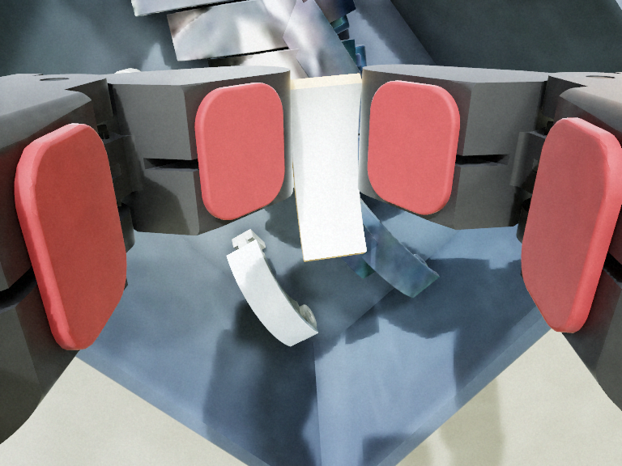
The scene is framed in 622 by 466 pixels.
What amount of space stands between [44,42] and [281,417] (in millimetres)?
235

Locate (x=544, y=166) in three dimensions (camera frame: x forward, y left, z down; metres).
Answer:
(0.087, -0.044, -0.012)

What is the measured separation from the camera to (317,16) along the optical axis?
0.662ft

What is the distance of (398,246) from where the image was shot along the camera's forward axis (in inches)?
9.77

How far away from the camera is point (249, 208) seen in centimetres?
13.0

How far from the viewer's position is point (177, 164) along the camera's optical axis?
0.119 metres

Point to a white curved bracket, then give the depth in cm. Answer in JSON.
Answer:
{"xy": [274, 318], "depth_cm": 26.6}

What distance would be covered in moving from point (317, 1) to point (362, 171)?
9.9 cm

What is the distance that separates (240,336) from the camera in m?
0.274

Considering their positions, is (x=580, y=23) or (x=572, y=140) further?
(x=580, y=23)

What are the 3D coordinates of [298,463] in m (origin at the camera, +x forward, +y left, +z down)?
(0.249, 0.007, 0.123)

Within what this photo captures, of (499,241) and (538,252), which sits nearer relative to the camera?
(538,252)

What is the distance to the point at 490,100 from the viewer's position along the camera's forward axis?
0.110 m

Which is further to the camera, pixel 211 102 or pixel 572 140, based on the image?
pixel 211 102

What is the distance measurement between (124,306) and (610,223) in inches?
8.42

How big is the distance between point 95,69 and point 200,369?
16.6 centimetres

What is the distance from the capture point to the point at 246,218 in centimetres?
28.1

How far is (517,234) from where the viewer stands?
4.83 inches
